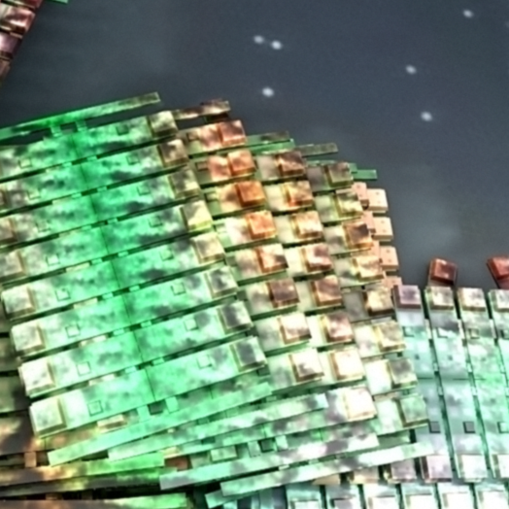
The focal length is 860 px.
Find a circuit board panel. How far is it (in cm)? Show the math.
Pixel: (119, 201)
Edge pixels: (3, 305), (218, 234)
Size in the image = √((218 - 3)² + (305 - 234)²) = 226 px
Real size ≈ 6.5 cm
Distance from the camera = focal length · real size / size in the image = 860 · 6.5 / 226 = 24.7 cm
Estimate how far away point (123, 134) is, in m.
0.275
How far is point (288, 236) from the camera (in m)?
0.272
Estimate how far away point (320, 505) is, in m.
0.250
